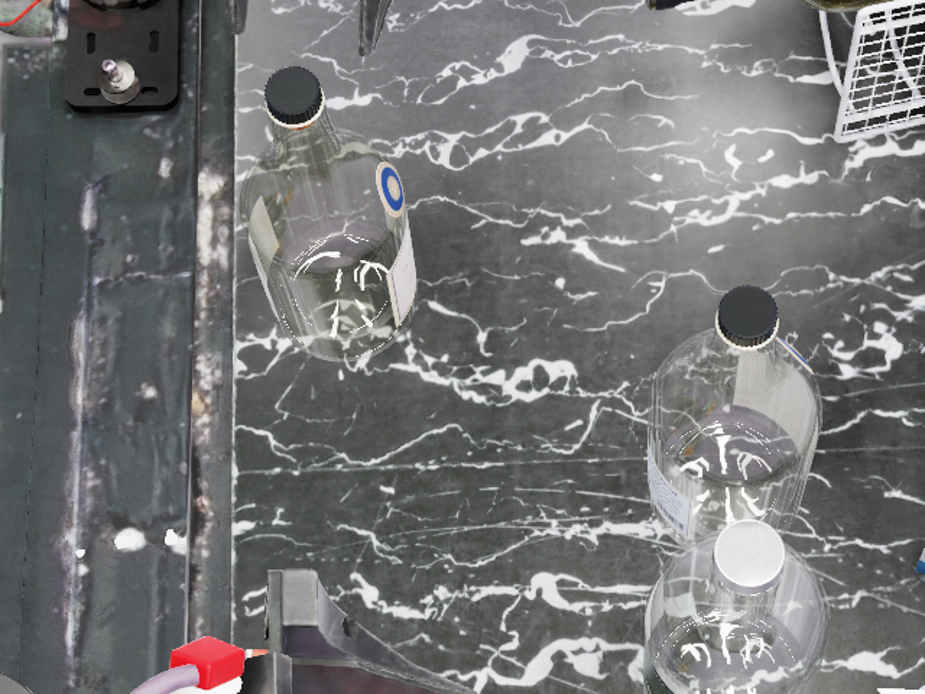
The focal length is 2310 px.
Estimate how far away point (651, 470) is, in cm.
126.0
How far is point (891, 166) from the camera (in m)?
1.397
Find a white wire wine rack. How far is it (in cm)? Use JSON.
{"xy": [857, 31], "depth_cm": 128.5}
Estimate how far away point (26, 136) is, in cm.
144.0
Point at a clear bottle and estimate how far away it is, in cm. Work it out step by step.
Position in the image: (347, 273)
Edges: (251, 252), (405, 203)
Apparent span = √((405 − 251)² + (252 − 203)²) = 162 px
Real span ≈ 8.8 cm
Distance = focal length × real span / apparent span = 2310 × 8.8 / 162 = 125.5 cm
